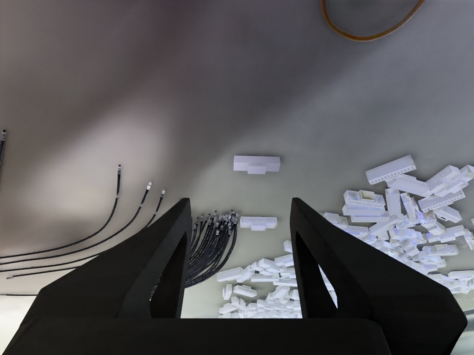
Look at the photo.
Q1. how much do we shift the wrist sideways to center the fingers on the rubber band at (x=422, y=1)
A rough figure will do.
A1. Right: 7 cm

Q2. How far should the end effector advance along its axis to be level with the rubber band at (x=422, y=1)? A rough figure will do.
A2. 4 cm

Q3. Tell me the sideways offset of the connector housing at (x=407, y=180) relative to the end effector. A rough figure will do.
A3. Right: 11 cm

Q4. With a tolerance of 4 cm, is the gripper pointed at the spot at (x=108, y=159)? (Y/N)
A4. N

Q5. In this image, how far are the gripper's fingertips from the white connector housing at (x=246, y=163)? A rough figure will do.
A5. 6 cm

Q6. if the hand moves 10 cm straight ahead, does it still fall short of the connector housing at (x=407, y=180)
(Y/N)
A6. N

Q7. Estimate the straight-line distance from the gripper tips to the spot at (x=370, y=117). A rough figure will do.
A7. 9 cm

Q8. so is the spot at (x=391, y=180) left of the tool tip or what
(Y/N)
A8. N

